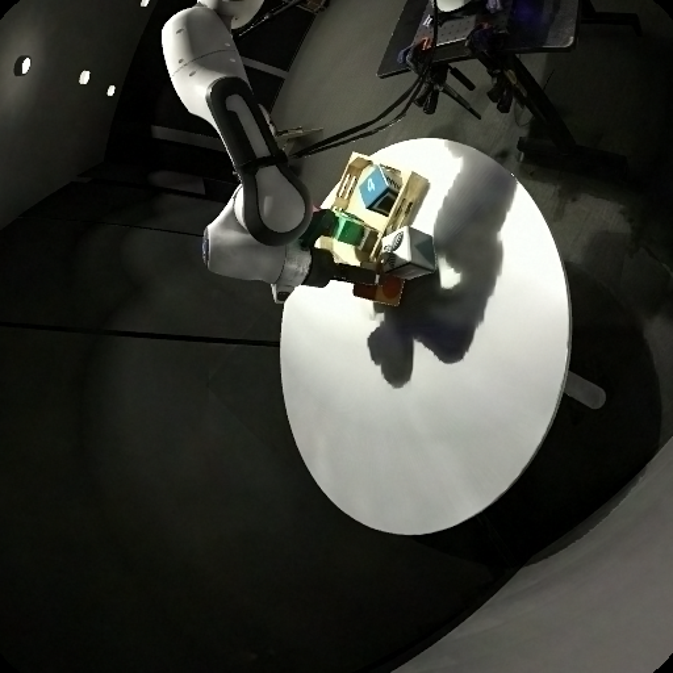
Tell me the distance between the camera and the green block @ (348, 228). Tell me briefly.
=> 0.703 m or so.
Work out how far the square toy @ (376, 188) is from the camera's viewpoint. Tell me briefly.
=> 0.640 m.
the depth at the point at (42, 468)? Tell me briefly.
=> Estimated at 0.609 m.
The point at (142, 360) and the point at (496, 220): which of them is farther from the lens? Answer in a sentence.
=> The point at (142, 360) is further.
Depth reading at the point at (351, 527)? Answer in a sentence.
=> The point at (351, 527) sits about 0.948 m away.
